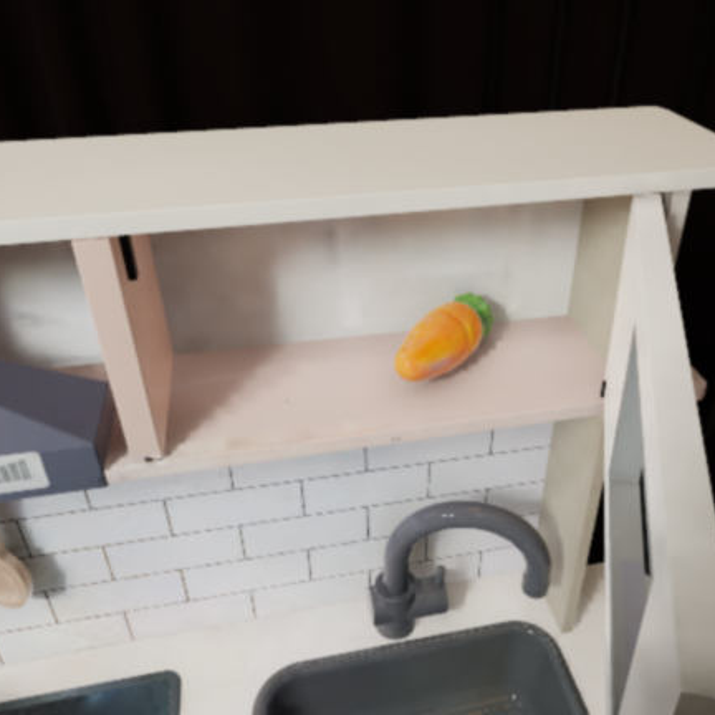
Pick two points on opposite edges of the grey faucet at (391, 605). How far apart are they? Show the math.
True span ≈ 5.3 cm
Edges: (369, 605), (434, 605)
Span in pixels = 434 - 369 = 65 px
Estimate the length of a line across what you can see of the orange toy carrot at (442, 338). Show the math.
True span ≈ 3.5 cm
Edges: (422, 318), (463, 358)
Span in pixels = sqrt((463 - 422)^2 + (358 - 318)^2) = 57 px
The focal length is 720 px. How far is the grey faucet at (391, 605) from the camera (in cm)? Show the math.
Depth = focal length * true span / span in pixels = 720 * 5.3 / 65 = 58.7 cm
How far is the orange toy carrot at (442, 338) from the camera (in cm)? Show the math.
Depth = focal length * true span / span in pixels = 720 * 3.5 / 57 = 44.2 cm
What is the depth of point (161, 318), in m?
0.428
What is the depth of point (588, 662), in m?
0.572
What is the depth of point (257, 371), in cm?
44.5
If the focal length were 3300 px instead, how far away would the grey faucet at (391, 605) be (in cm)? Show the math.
Depth = focal length * true span / span in pixels = 3300 * 5.3 / 65 = 269.1 cm
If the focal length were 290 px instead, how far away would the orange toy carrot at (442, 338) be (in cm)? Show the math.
Depth = focal length * true span / span in pixels = 290 * 3.5 / 57 = 17.8 cm
